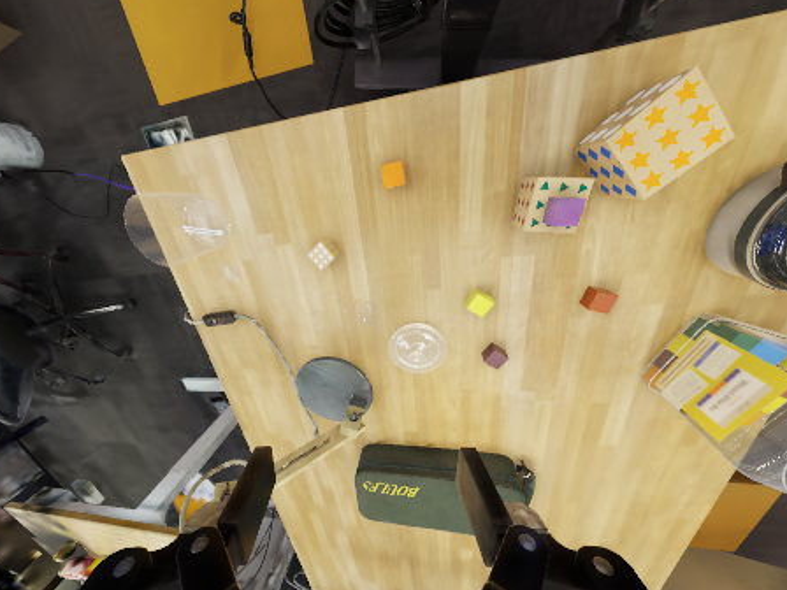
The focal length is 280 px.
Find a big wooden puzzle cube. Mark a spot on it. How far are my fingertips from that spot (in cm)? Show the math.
Where the fingertips would meet: at (366, 445), depth ≈ 14.4 cm
Big wooden puzzle cube: at (668, 109), depth ≈ 24.0 cm
Ahead = object depth − fingertip depth = 24.0 − 14.4 = 9.6 cm
Right of the fingertips ≈ 25.5 cm
Down from the fingertips ≈ -24.3 cm
Total distance = √(ahead² + right² + down²) = √(9.6² + 25.5² + (-24.3)²) = 36.5 cm
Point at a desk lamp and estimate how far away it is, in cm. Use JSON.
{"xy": [322, 378], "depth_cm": 52.2}
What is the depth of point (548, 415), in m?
0.480
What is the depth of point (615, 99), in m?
0.293
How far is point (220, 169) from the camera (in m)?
0.397
